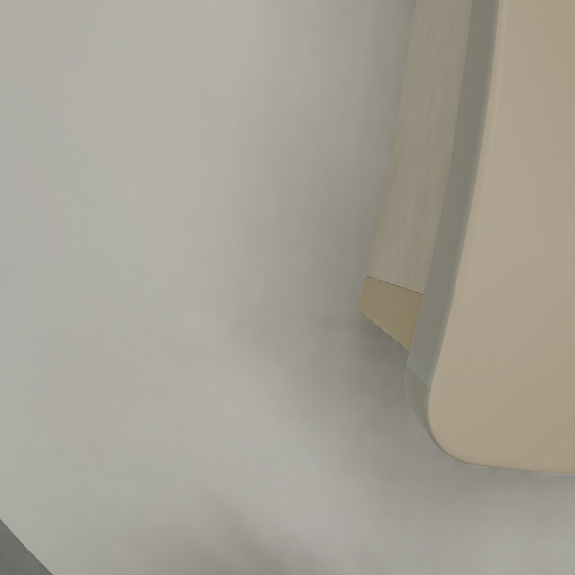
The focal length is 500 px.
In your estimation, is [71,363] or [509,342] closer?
[509,342]

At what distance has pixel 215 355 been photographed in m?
0.152

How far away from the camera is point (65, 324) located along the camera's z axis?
151 millimetres

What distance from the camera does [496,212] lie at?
0.045 metres

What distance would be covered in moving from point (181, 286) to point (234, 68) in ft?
0.230

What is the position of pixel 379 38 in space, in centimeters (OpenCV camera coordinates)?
(2.9, -7.9, 14.3)

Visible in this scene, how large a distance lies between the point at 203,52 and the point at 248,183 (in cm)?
4.6

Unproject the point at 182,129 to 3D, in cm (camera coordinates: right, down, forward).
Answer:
(-3.2, -4.9, 14.6)

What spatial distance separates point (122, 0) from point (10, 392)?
0.459ft

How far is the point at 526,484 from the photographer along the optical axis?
0.515ft

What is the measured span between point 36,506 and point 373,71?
193 mm

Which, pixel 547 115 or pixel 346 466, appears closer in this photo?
pixel 547 115

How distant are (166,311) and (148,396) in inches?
1.12

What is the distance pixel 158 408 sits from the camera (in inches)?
6.05

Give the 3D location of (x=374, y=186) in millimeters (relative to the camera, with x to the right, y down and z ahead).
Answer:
(26, -31, 147)

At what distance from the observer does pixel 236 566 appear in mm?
159

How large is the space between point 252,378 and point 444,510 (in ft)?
0.275

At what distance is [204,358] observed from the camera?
0.499ft

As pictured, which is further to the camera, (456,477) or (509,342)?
(456,477)

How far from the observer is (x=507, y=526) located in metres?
0.159

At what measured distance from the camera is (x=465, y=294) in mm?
45
